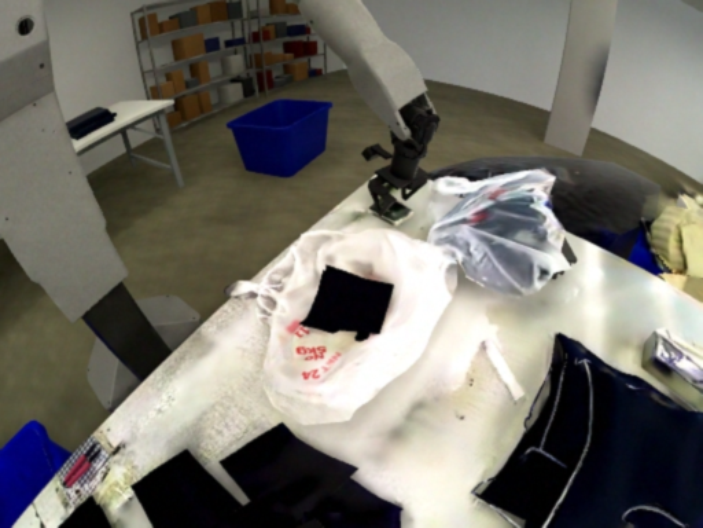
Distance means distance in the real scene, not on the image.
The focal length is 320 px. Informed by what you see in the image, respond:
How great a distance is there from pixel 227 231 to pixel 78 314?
154.5cm

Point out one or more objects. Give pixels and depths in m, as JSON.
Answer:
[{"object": "dark fabric panel", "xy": [628, 462], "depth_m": 0.237}, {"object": "white plastic bag", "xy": [295, 388], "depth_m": 0.381}, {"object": "translucent plastic bag", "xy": [508, 238], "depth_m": 0.505}]

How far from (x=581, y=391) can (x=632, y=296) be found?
370mm

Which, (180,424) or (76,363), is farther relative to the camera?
(76,363)

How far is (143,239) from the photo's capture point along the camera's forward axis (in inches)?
74.97

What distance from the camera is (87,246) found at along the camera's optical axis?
43.6 cm

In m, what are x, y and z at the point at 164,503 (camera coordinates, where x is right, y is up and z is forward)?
(-0.240, -0.306, 0.275)

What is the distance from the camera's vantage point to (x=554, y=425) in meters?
0.334

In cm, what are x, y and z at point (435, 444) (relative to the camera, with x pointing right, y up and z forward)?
(11.2, -23.9, 36.5)

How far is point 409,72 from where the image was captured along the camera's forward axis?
0.487m

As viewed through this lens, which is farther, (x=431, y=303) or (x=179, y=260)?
(x=179, y=260)

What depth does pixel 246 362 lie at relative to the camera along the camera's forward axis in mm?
458

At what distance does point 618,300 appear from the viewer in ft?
1.727

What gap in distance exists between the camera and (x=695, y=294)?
0.773 meters

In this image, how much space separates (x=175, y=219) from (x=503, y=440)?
234.4cm

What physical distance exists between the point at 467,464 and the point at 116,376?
97.1cm

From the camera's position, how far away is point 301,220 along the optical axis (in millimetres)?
2007

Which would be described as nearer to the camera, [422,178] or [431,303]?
[431,303]
